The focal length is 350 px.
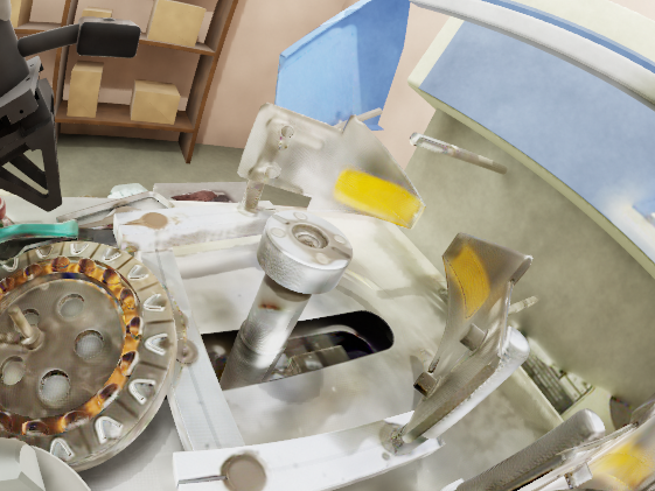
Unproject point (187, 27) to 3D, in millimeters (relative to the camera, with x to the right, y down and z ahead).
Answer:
(-757, -1204, 1574)

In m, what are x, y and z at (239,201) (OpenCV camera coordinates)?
(-0.361, -0.183, 1.416)

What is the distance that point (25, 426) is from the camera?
113 mm

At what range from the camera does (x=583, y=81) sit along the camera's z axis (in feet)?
0.921

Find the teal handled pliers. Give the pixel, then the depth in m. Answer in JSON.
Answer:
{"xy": [70, 229], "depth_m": 0.245}

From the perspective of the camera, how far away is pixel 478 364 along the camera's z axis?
0.126m

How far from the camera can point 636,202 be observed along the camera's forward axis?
0.789 feet

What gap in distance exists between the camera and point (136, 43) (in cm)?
17.8

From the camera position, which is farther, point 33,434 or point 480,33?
point 480,33

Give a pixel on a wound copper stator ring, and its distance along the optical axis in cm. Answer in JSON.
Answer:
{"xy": [72, 307], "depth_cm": 19.1}

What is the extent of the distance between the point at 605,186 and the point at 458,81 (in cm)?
22.4

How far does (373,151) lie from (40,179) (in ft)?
0.924

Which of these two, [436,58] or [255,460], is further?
[436,58]

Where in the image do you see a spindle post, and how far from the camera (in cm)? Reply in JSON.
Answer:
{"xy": [316, 257], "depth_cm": 18.9}

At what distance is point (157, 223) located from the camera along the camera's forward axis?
250 millimetres

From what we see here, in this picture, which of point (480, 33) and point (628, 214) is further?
point (480, 33)

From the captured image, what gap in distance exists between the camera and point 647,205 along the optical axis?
232 mm

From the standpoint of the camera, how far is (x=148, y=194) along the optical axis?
0.350m

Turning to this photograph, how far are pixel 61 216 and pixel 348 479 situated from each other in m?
0.318

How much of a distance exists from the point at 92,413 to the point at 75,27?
23.2 centimetres
